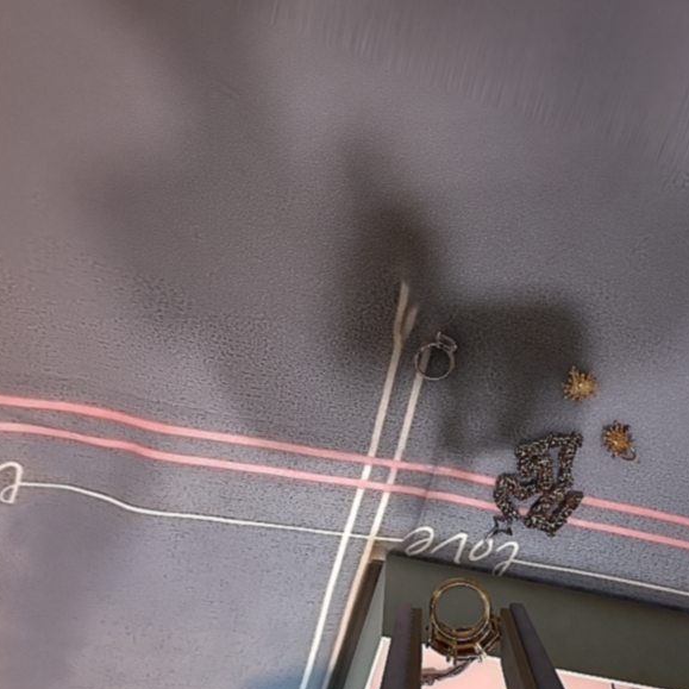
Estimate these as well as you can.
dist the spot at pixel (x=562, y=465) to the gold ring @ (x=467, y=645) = 11.0 cm
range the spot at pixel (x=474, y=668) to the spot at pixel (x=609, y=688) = 9.0 cm
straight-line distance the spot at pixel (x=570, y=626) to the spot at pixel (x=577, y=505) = 6.2 cm
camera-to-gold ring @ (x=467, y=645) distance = 10.7 cm
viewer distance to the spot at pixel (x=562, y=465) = 17.8 cm
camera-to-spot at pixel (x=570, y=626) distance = 17.0 cm
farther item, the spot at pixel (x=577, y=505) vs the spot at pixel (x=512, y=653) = the spot at pixel (x=577, y=505)
